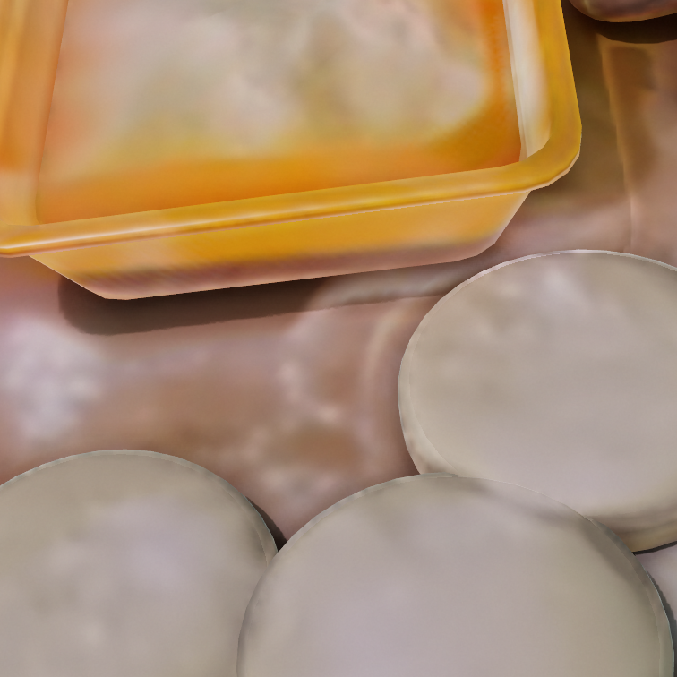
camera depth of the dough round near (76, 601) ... 9.0 inches
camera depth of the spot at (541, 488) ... 9.2 inches
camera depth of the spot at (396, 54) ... 11.9 inches
